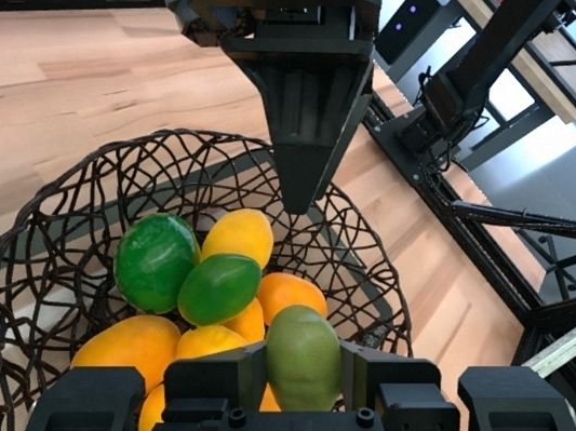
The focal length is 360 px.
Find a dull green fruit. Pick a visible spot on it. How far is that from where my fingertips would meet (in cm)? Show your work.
Where the fingertips would meet: pixel (302, 343), depth: about 20.9 cm
Dull green fruit: pixel (291, 345), depth: about 17.6 cm
Ahead = object depth - fingertip depth = 17.6 - 20.9 = -3.3 cm
Right of the fingertips: about -0.5 cm
Down from the fingertips: about -1.1 cm
Straight-line distance = sqrt(ahead^2 + right^2 + down^2) = sqrt((-3.3)^2 + (-0.5)^2 + (-1.1)^2) = 3.5 cm
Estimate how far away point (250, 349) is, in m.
0.167
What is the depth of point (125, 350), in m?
0.247
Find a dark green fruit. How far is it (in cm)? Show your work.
Position in the image: (226, 284)
Edge pixels: (187, 320), (250, 257)
Apparent size = sqrt((250 - 187)^2 + (320 - 257)^2) = 89 px
Real size: about 6.6 cm
Depth = focal length * real size / apparent size = 360 * 6.6 / 89 = 26.7 cm
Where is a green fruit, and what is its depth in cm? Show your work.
Position in the image: (166, 260)
Edge pixels: (131, 304), (179, 217)
Apparent size = sqrt((179 - 131)^2 + (304 - 217)^2) = 99 px
Real size: about 8.0 cm
Depth = focal length * real size / apparent size = 360 * 8.0 / 99 = 29.1 cm
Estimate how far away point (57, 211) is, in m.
0.253
